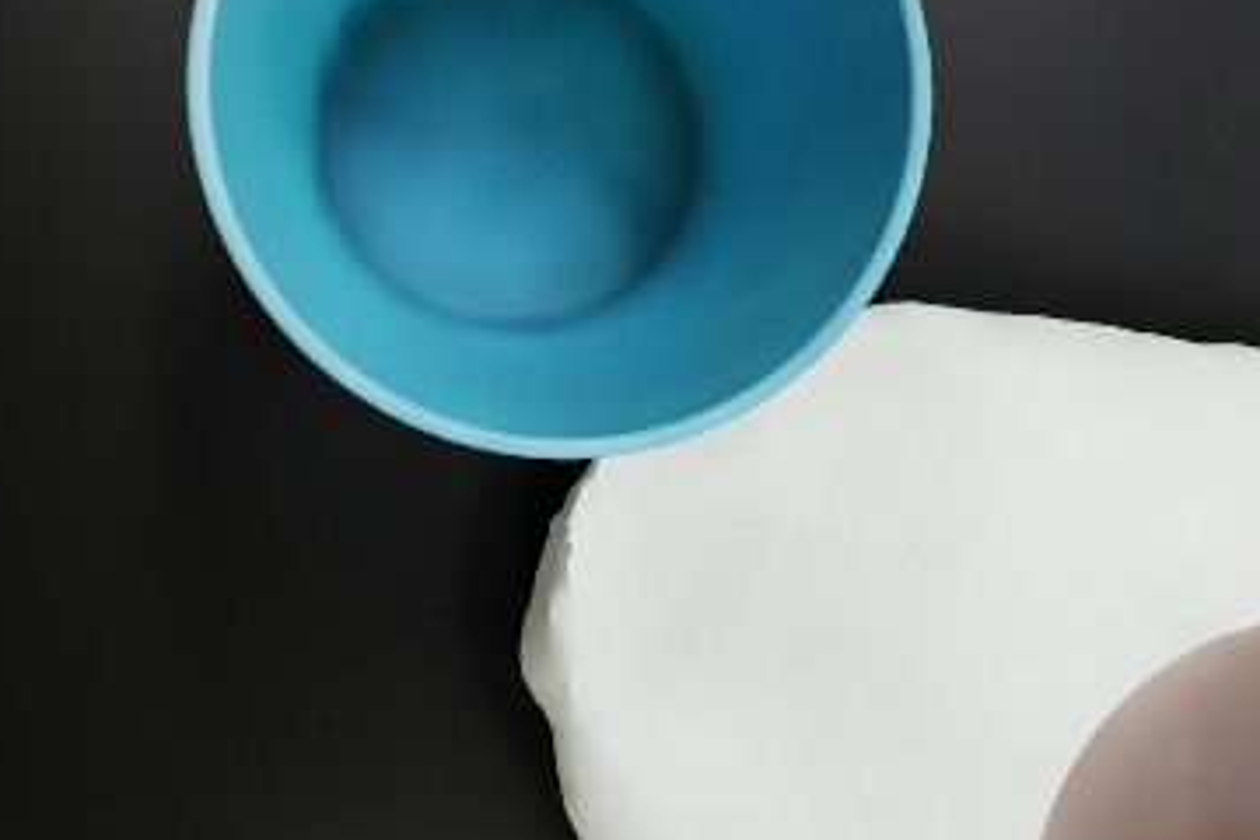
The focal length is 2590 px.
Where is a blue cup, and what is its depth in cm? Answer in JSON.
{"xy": [610, 159], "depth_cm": 35.9}
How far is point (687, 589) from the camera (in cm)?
36.1
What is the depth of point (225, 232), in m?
0.271
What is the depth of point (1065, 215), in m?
0.381
